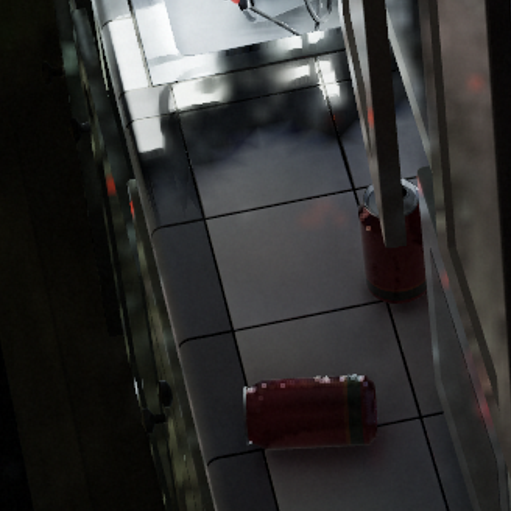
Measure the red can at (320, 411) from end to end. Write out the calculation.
Real size: about 12.4 cm
Opposite edges: (243, 415), (376, 409)
Size in pixels = sqrt((376 - 243)^2 + (415 - 409)^2) = 133 px
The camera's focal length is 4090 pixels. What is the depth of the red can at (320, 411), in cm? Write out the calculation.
Depth = focal length * real size / size in pixels = 4090 * 12.4 / 133 = 381.3 cm
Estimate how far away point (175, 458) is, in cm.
442.6
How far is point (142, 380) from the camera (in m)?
4.92
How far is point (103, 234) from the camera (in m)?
4.97
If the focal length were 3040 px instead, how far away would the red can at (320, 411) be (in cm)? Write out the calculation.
Depth = focal length * real size / size in pixels = 3040 * 12.4 / 133 = 283.4 cm
